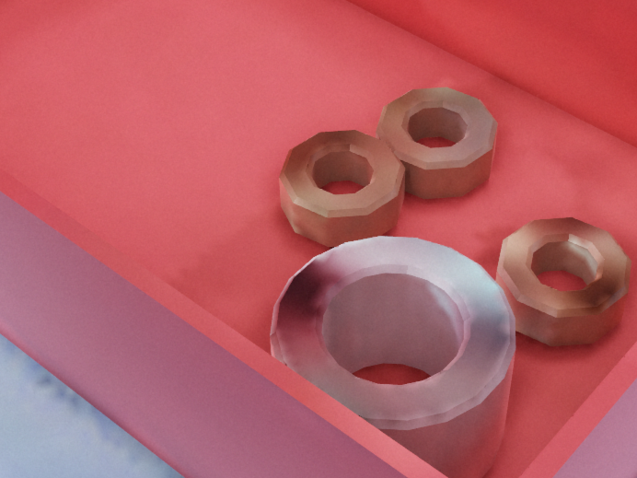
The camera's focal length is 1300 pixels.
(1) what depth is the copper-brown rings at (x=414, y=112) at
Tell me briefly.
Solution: Maybe 257 mm.
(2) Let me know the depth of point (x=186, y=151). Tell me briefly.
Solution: Looks like 264 mm.
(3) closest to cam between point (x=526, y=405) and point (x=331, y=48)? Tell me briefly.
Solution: point (x=526, y=405)
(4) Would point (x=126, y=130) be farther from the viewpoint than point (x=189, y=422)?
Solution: Yes.
